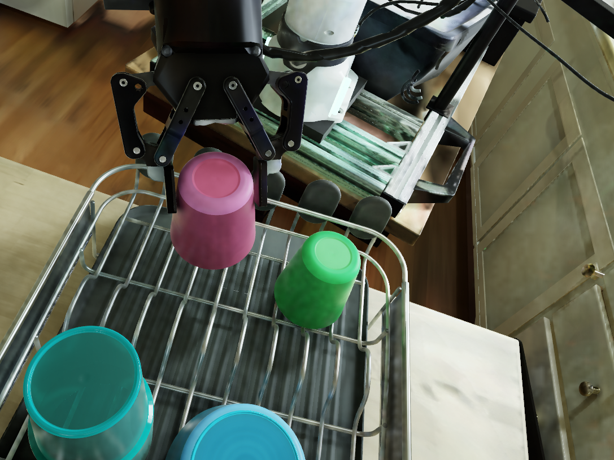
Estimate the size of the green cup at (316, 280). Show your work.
Real size ≈ 10.4 cm
Opposite edges: (295, 323), (340, 234)
Size in pixels = √((340 − 295)² + (323 − 234)²) = 100 px
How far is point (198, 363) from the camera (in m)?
0.424
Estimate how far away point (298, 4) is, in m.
0.682
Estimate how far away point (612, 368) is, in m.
0.926
